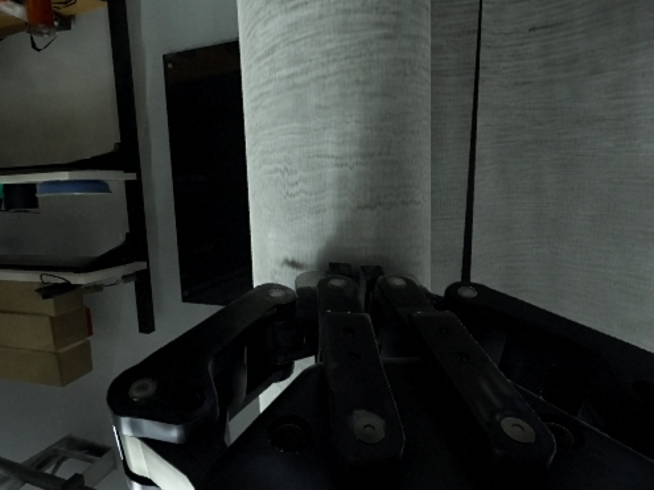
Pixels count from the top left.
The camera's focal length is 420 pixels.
how far away is the orange-red tumbler at (41, 13) from the camera in this shot
(Unit: centimetres)
Answer:
Roughly 123.2 centimetres from the viewpoint.
The surface at (596, 167) is how far from the camera, in centimetres?
Answer:
It's 22.6 centimetres away.
Tell me if the surface at (21, 21) is farther away than the surface at (283, 333). Answer yes or no.
Answer:
Yes.
How far does the surface at (122, 313) lie from the point of view of this shot, in centimetres?
Answer:
Depth: 169.5 centimetres.
Relative to the camera, is the surface at (283, 330) farther off than the surface at (461, 222)? Answer yes or no.
Answer:
No.
What's the depth of the surface at (646, 171) in this frame, in centimetres?
Answer:
The surface at (646, 171) sits about 20.9 centimetres away.
